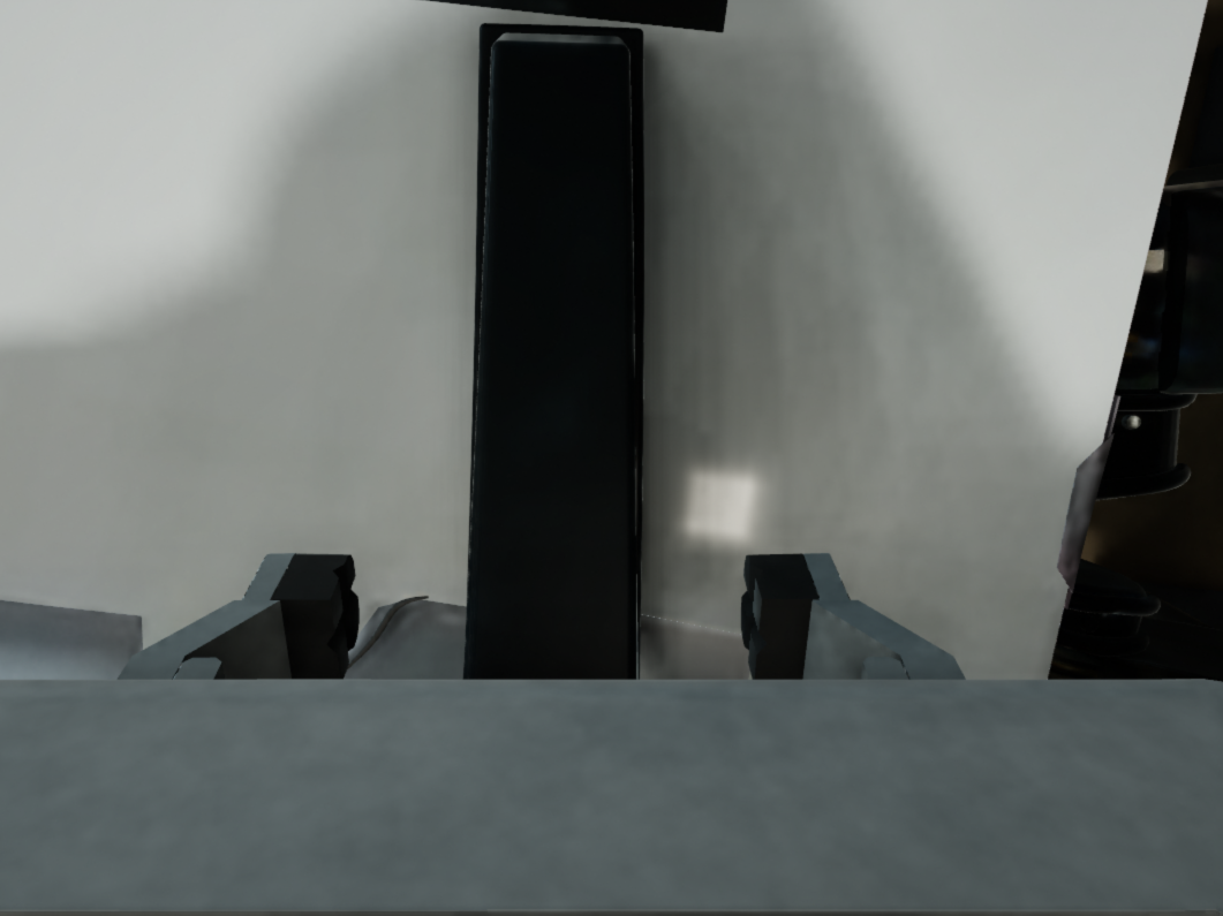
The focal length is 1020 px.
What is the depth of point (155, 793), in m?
0.115
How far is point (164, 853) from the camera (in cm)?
10.8
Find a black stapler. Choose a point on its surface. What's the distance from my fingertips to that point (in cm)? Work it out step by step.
Where the fingertips would meet: pixel (549, 582), depth: about 18.7 cm
Black stapler: pixel (542, 573), depth: about 17.5 cm
Ahead = object depth - fingertip depth = 17.5 - 18.7 = -1.2 cm
Right of the fingertips: about -0.1 cm
Down from the fingertips: about -0.3 cm
Straight-line distance = sqrt(ahead^2 + right^2 + down^2) = sqrt((-1.2)^2 + (-0.1)^2 + (-0.3)^2) = 1.2 cm
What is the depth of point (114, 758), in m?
0.119
